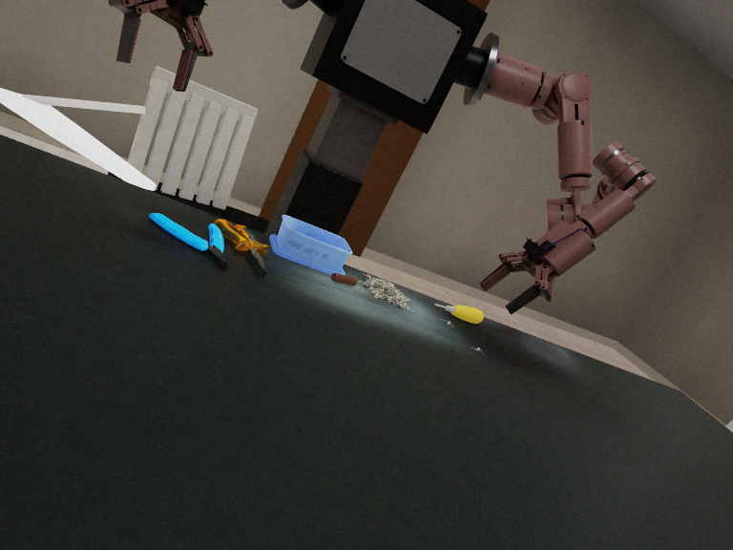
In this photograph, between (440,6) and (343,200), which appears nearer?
(440,6)

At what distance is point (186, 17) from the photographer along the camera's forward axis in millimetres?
756

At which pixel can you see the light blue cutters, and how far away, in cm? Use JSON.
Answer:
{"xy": [219, 244], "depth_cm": 71.2}

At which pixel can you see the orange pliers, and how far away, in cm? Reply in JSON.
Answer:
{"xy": [243, 239], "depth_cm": 75.2}

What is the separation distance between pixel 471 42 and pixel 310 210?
1.669 ft

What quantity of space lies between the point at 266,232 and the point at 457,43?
24.61 inches

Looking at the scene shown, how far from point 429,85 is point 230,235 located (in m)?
0.675

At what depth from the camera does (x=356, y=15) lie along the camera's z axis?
1136 mm

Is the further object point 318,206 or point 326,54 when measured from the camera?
point 318,206

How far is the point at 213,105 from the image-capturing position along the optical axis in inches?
80.64

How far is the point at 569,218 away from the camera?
49.06 inches

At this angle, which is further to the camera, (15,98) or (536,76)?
(15,98)

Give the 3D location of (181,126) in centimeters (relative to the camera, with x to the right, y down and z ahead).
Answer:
(-66.1, -53.1, 201.3)

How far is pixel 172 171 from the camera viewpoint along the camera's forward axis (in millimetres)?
2042

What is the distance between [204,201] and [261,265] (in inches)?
60.92

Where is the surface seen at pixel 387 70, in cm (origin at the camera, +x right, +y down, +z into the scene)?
(4.3, -43.3, 119.1)

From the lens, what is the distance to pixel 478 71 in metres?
1.276

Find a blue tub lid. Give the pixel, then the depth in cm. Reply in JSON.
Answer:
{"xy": [273, 242], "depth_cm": 83.4}

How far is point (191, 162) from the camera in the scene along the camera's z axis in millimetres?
2071

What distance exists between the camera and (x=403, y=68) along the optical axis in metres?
1.198
